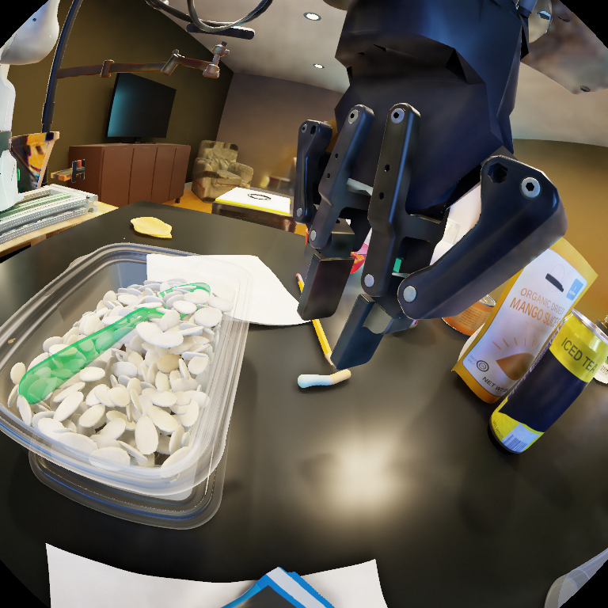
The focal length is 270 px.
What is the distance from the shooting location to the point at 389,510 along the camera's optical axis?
5.32 inches

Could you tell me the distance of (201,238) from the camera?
0.427 meters

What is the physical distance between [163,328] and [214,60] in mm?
732

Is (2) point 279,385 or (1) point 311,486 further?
(2) point 279,385

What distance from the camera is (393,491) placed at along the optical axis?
14.8 centimetres

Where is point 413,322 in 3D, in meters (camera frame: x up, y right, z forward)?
(-0.025, 0.146, 0.344)

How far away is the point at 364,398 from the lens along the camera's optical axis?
0.221m

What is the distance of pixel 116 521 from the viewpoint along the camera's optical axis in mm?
86

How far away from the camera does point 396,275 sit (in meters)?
0.092

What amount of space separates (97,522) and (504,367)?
34.9 centimetres

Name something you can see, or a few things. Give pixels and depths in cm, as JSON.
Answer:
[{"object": "small bent rod", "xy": [336, 378], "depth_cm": 22.2}, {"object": "drink can", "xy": [563, 373], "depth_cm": 14.2}, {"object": "green spoon", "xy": [55, 375], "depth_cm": 9.6}, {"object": "snack pouch", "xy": [511, 323], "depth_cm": 21.0}]

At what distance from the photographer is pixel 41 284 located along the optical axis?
0.210m

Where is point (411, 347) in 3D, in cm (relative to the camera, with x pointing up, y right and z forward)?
(-5.3, 13.0, 31.1)

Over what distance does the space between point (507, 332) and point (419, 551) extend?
0.681ft

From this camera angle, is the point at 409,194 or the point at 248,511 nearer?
the point at 409,194

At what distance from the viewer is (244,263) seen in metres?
0.377

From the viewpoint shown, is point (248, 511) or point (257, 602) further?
point (248, 511)

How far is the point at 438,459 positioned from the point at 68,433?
0.241 metres
